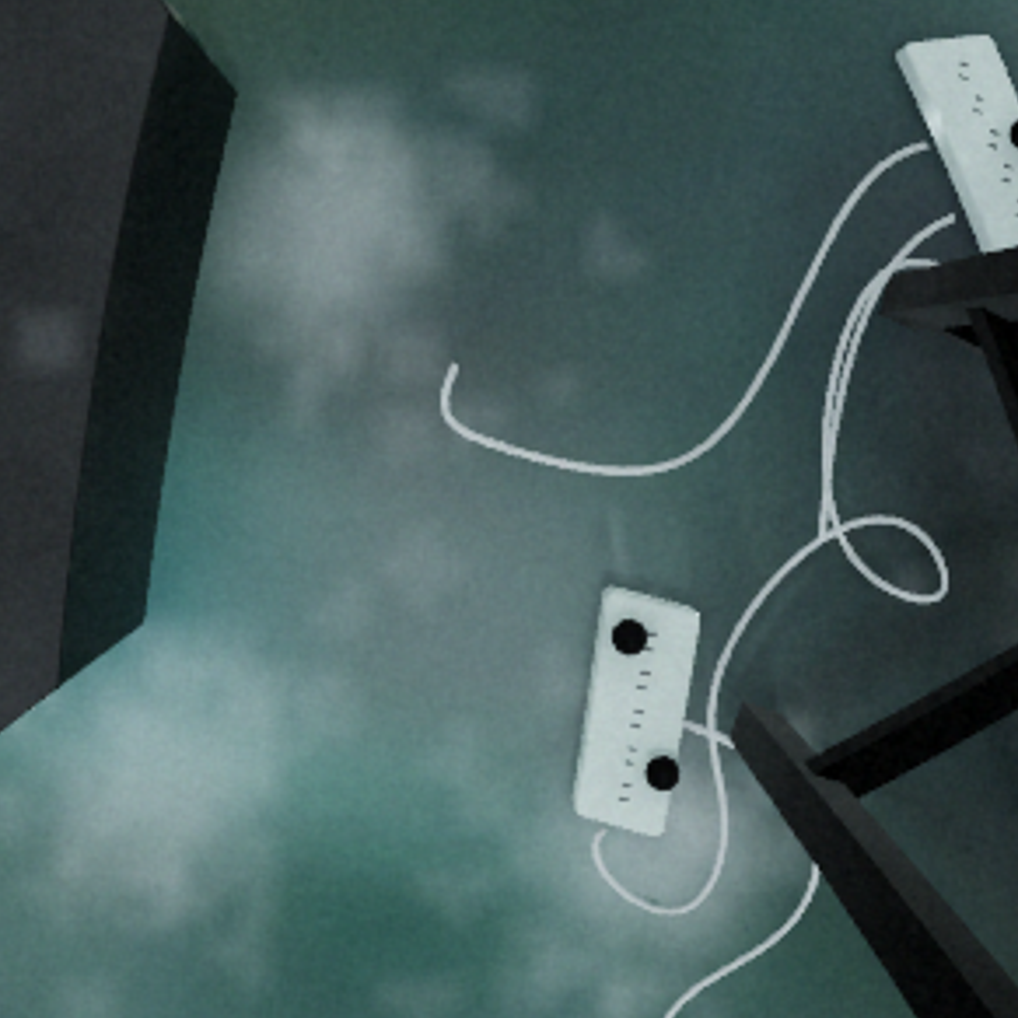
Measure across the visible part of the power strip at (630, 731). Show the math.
Real span ≈ 22.0 cm
Opposite edges: (615, 825), (652, 598)
Span in the image = sqrt((652 - 615)^2 + (825 - 598)^2) = 230 px
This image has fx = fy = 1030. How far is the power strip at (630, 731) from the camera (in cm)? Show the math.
Distance = focal length * real span / span in the image = 1030 * 22.0 / 230 = 98.5 cm
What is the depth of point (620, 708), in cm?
93.6
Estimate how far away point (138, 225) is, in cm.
64.9
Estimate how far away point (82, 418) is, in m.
0.65
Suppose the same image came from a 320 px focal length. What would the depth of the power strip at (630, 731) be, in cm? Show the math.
Distance = focal length * real span / span in the image = 320 * 22.0 / 230 = 30.6 cm
